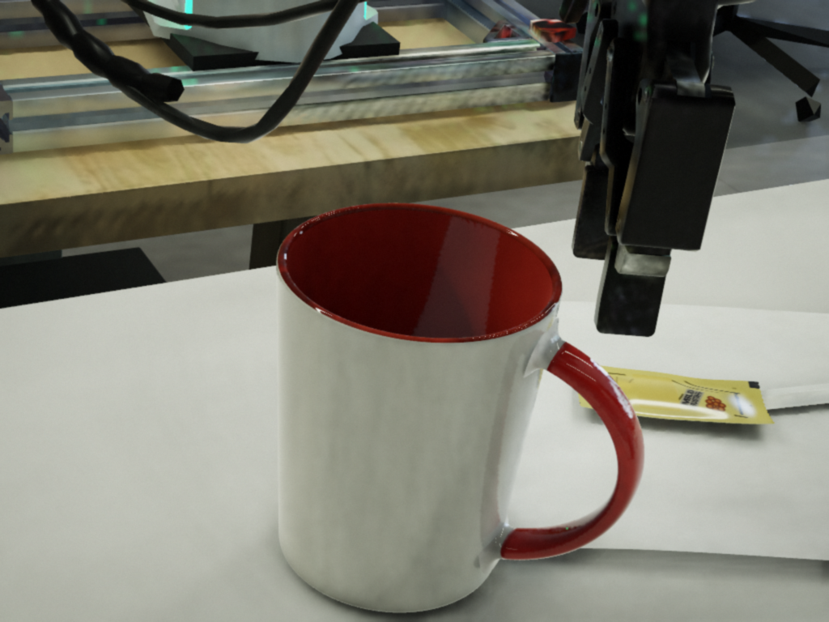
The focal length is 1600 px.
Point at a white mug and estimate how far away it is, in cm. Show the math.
Location: (386, 326)
Edges: (458, 210), (462, 597)
Size in pixels = √((462 − 458)² + (597 − 210)²) = 387 px
Physical size ≈ 12.8 cm
Depth = focal length × physical size / size in pixels = 1600 × 12.8 / 387 = 52.9 cm
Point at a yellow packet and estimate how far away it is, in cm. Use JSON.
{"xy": [689, 405], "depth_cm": 64.4}
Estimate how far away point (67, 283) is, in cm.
201.4
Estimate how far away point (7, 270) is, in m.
2.026
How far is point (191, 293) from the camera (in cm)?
69.2
